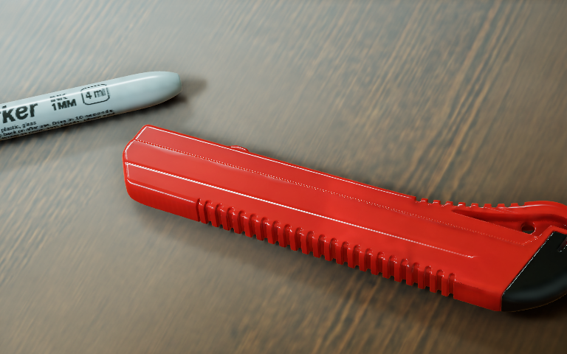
- Kindly provide the distance between pixel (446, 308) and the red box cutter located at (207, 189). Reply in plain English.
- Looks like 81 mm.
- Depth to pixel (128, 113), please. Reply in plain English.
- I'd say 622 mm.
- Quick check: how far is pixel (480, 274) from pixel (176, 226)? Reply in plain English.
- roughly 97 mm
